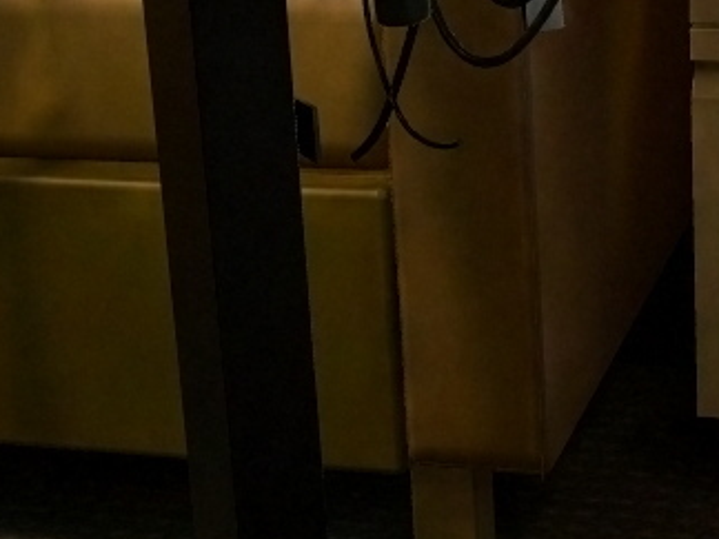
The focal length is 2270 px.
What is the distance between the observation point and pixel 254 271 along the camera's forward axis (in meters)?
1.17

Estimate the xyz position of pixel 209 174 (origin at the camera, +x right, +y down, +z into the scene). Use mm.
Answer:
(-76, -48, 1146)

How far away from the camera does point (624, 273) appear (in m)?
1.85

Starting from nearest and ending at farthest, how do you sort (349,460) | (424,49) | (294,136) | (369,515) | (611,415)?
(294,136), (424,49), (349,460), (369,515), (611,415)

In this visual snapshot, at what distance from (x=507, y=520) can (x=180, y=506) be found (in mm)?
268

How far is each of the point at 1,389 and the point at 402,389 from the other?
32.0 cm

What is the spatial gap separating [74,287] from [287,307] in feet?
1.73

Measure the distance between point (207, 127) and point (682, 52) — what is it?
99.9cm

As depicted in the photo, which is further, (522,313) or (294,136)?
(522,313)

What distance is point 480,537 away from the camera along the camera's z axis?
1685 mm

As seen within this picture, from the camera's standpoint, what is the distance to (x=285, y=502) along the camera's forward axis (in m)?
1.22

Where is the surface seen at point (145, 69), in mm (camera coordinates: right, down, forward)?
(-154, -144, 1635)

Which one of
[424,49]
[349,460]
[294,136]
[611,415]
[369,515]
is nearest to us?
[294,136]

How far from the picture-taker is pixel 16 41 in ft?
5.45

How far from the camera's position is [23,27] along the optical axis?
5.427ft

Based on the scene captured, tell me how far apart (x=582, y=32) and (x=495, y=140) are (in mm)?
168

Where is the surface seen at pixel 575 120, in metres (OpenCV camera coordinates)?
(0.158, -0.109, 1.657)

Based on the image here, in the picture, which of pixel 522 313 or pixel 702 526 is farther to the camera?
pixel 702 526

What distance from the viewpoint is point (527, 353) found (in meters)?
1.59

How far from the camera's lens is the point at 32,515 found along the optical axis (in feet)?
6.07

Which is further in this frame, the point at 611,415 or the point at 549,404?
the point at 611,415

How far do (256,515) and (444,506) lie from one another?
18.84 inches

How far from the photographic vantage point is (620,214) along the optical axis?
5.982ft
